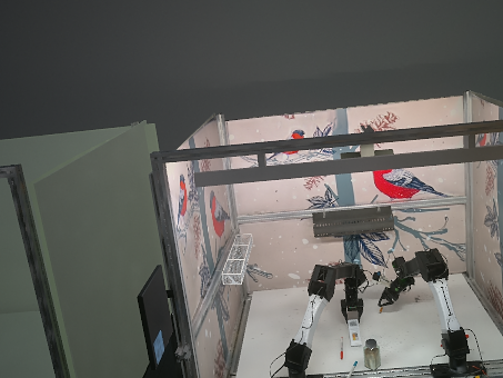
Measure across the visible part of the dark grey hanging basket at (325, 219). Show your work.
True span ≈ 40.6 cm
Opposite edges: (313, 223), (392, 215)
Span in the image = √((392 - 313)² + (223 - 215)²) = 79 px
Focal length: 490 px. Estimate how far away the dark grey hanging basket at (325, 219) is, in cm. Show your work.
Depth = focal length × true span / span in the image = 490 × 40.6 / 79 = 251.8 cm
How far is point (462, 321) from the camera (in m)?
2.165
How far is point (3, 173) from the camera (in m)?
1.395
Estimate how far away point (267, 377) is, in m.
1.927
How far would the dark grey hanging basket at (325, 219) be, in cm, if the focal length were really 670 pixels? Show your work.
Depth = focal length × true span / span in the image = 670 × 40.6 / 79 = 344.3 cm
